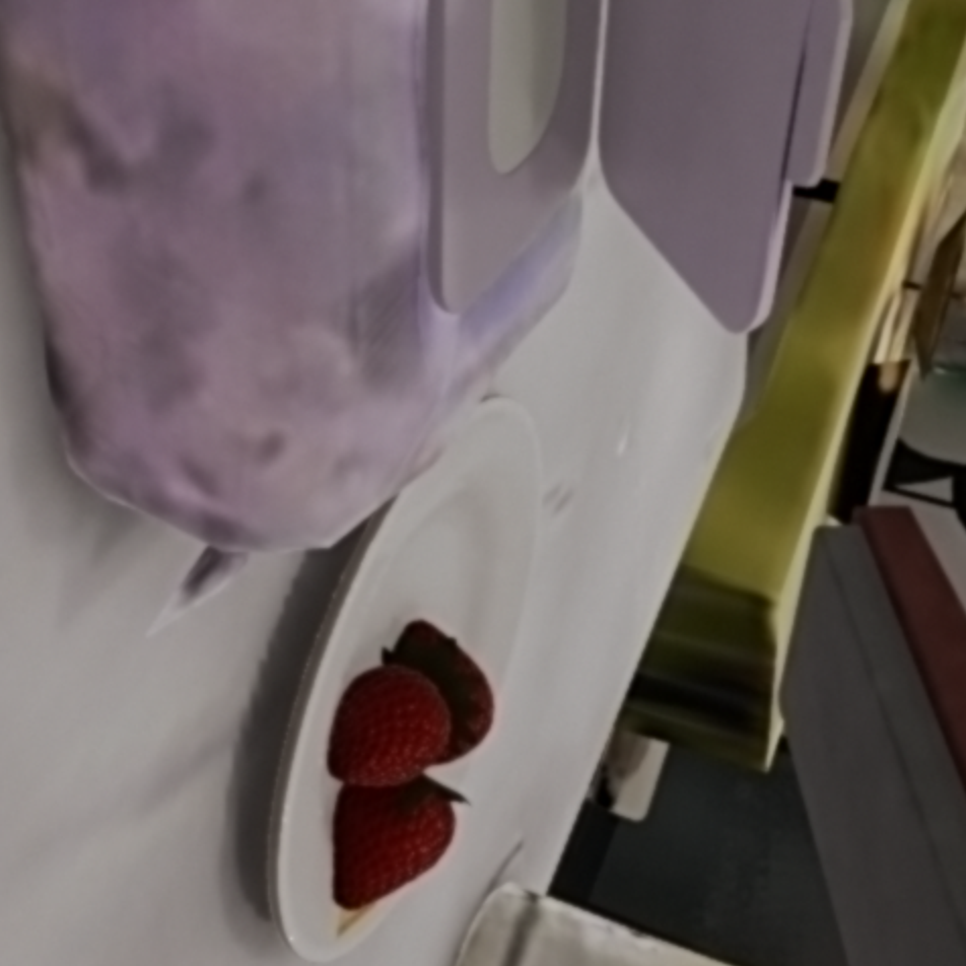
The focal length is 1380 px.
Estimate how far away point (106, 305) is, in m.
0.196
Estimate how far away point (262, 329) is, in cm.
18.7
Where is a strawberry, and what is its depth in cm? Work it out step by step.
Location: (404, 725)
Edges: (369, 669), (430, 766)
Apparent span = √((430 − 369)² + (766 − 669)²) = 115 px
Actual span ≈ 2.8 cm
Distance from the camera = focal length × actual span ÷ apparent span = 1380 × 2.8 ÷ 115 = 33.6 cm
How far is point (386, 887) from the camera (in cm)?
35.3
